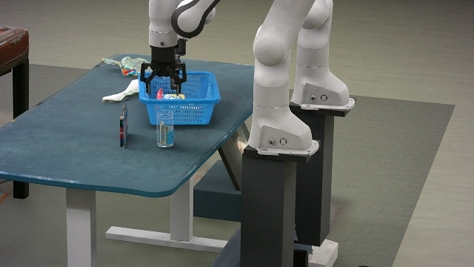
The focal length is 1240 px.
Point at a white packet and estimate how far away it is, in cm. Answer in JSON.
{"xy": [128, 93], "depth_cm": 442.8}
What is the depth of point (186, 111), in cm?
411.2
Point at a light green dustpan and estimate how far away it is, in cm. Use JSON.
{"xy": [132, 70], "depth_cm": 467.5}
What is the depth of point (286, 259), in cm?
400.9
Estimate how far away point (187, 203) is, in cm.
491.1
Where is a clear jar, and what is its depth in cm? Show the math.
Pixel: (167, 130)
Edges: (165, 109), (165, 147)
Size in pixels = 147 − 109 = 38 px
True size ≈ 12.1 cm
Depth = focal length × true size / size in pixels = 1240 × 12.1 / 38 = 394.8 cm
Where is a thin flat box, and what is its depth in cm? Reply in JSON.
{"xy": [122, 144], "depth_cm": 391.7}
